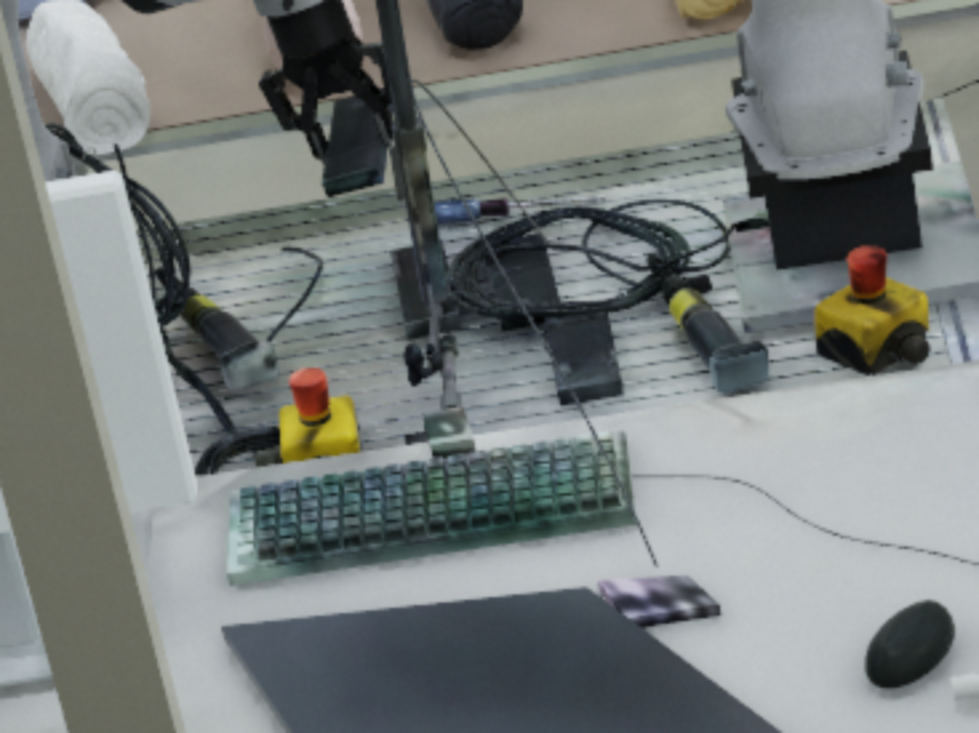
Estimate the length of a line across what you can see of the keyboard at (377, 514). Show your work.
Actual size ≈ 35.8 cm
Edge pixels: (229, 537), (631, 476)
Size in pixels = √((631 − 229)² + (537 − 476)²) = 407 px
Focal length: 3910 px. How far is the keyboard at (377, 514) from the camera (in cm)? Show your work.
Distance from the camera = focal length × actual size ÷ size in pixels = 3910 × 35.8 ÷ 407 = 343.9 cm
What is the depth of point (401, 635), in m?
3.298
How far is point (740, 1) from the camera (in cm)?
397.3
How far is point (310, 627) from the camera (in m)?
3.337
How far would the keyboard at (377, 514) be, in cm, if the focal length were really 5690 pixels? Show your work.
Distance from the camera = focal length × actual size ÷ size in pixels = 5690 × 35.8 ÷ 407 = 500.5 cm
